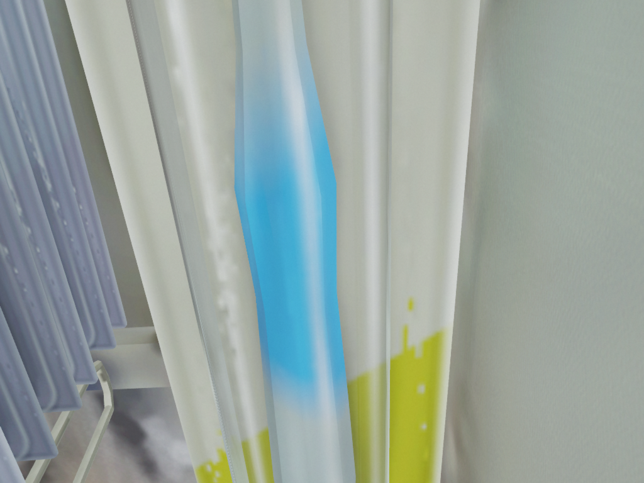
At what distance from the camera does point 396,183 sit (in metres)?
0.068

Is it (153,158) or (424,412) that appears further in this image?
(424,412)

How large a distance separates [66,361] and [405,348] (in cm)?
15.3

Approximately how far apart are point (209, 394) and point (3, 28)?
15.0 centimetres

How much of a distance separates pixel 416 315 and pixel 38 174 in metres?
0.169

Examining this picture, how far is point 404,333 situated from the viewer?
8.0cm

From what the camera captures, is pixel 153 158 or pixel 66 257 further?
pixel 66 257

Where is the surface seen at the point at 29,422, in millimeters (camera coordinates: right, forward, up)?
(-94, 173, -59)

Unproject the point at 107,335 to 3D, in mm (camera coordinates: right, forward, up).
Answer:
(-92, 230, -40)

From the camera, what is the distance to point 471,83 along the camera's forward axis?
0.201 ft

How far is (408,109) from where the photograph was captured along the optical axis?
6.3 centimetres

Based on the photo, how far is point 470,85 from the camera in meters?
0.061

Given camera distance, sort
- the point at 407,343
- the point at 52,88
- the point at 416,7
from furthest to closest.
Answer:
the point at 52,88
the point at 407,343
the point at 416,7

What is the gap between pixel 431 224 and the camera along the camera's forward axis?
7.0 centimetres

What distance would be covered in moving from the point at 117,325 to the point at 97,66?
0.207 m

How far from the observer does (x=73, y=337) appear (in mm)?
203

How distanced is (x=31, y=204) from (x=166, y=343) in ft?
0.401

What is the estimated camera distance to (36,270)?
172 mm

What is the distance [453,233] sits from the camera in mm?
71

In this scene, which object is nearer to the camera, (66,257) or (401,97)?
(401,97)

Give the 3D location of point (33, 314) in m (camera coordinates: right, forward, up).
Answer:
(-0.097, 0.180, -0.025)

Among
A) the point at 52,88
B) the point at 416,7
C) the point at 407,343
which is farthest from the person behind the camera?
the point at 52,88
